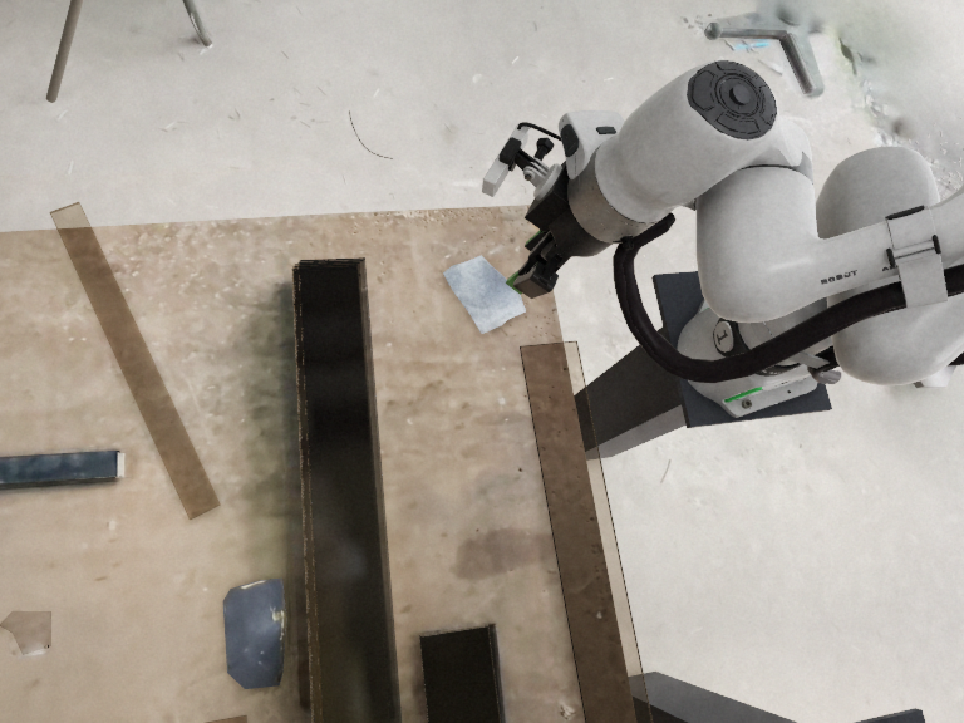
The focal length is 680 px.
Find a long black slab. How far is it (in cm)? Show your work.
Location: (342, 333)
Edge pixels: (311, 493), (383, 489)
Apparent span = sqrt((383 - 311)^2 + (493 - 489)^2) = 72 px
Actual span ≈ 8.8 cm
Distance = focal length * actual span / apparent span = 680 * 8.8 / 72 = 83.1 cm
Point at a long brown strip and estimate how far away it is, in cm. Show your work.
Location: (585, 556)
Edge pixels: (553, 540), (614, 529)
Apparent span = sqrt((614 - 553)^2 + (540 - 529)^2) = 62 px
Actual span ≈ 8.9 cm
Distance = focal length * actual span / apparent span = 680 * 8.9 / 62 = 97.6 cm
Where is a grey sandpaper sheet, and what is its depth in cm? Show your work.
Location: (481, 285)
Edge pixels: (465, 261), (505, 321)
Apparent span = sqrt((505 - 465)^2 + (321 - 261)^2) = 72 px
Actual span ≈ 10.8 cm
Distance = focal length * actual span / apparent span = 680 * 10.8 / 72 = 102.0 cm
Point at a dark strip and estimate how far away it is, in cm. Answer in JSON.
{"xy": [308, 525], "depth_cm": 83.5}
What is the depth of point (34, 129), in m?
1.80
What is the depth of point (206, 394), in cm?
90.9
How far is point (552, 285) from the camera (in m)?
0.71
